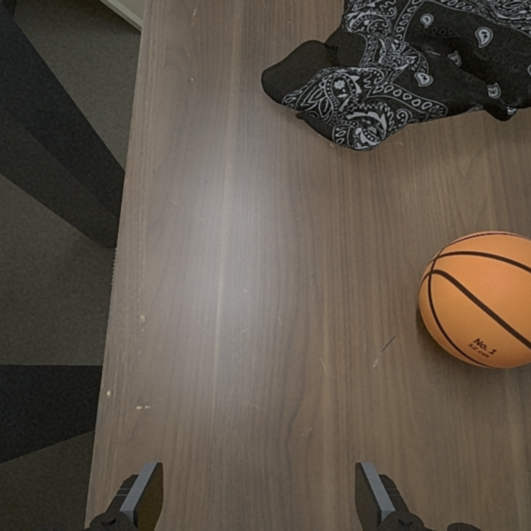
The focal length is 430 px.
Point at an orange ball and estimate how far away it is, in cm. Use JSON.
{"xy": [465, 304], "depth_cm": 33.0}
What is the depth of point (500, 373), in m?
0.414
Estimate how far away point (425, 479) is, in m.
0.392
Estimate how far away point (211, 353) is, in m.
0.419
